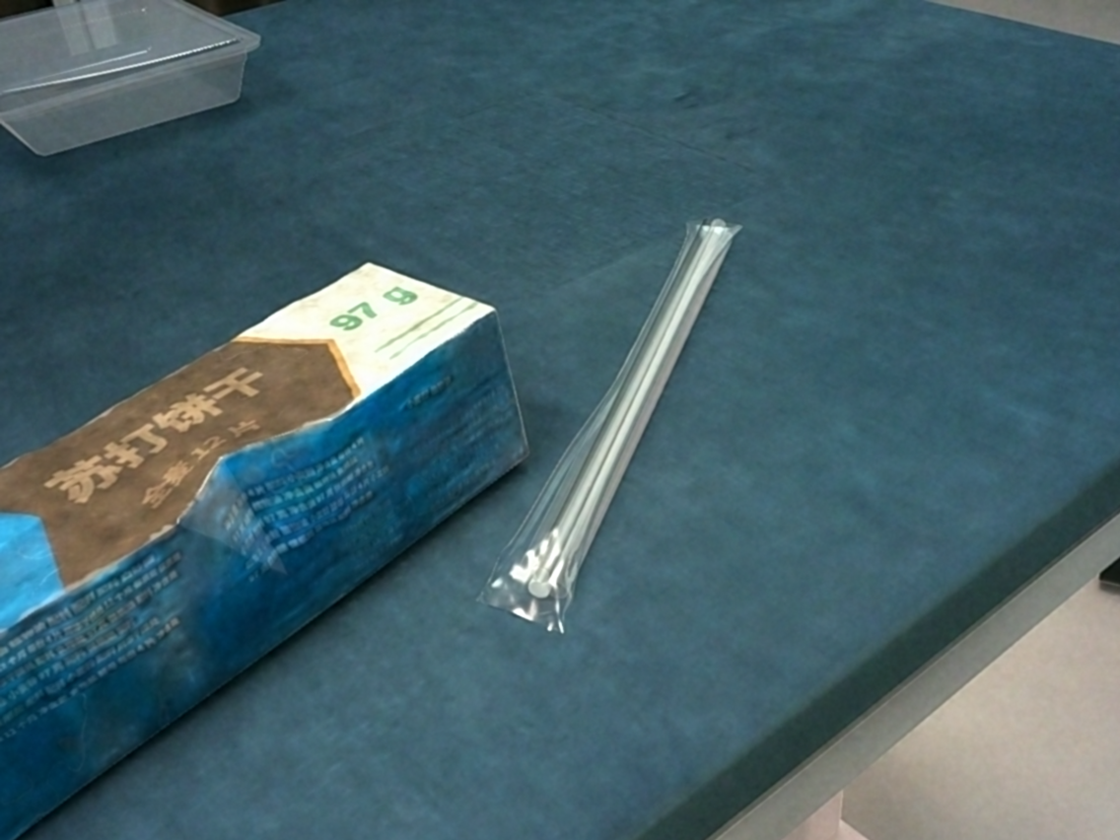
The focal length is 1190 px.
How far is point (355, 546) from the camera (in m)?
0.295
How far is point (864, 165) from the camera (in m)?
0.496
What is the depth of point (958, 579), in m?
0.298
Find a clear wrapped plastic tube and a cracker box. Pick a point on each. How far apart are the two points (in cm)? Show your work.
Clear wrapped plastic tube: at (543, 590), depth ~ 28.5 cm
Cracker box: at (372, 369), depth ~ 29.4 cm
Offset in the image plane ~ 6.9 cm
Depth offset = 29.4 - 28.5 = 0.9 cm
Total distance = sqrt(offset in the image plane**2 + depth offset**2) = sqrt(6.9**2 + 0.9**2) = 7.0 cm
